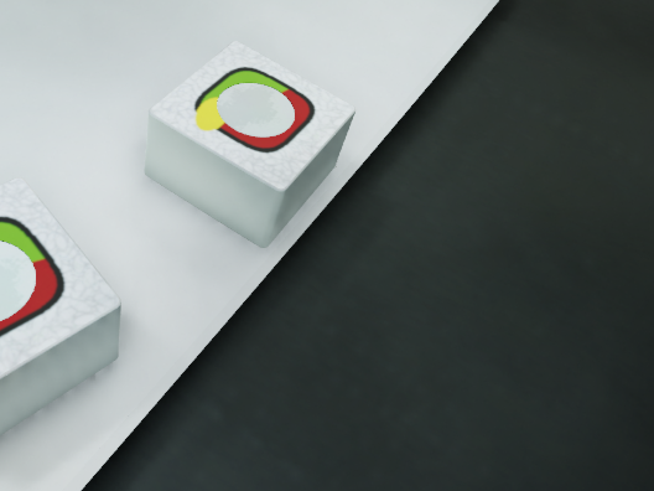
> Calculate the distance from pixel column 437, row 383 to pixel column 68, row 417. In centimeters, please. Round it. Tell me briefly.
8 cm or so.
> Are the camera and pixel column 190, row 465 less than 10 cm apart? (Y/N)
N
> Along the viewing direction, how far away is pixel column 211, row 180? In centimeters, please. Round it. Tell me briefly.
Looks like 16 cm.
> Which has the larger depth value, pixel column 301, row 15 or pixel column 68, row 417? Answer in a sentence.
Pixel column 301, row 15 is further.
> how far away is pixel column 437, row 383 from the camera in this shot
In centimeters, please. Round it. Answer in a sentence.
The depth is 17 cm.
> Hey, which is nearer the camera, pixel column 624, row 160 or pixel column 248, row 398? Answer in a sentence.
That would be pixel column 248, row 398.
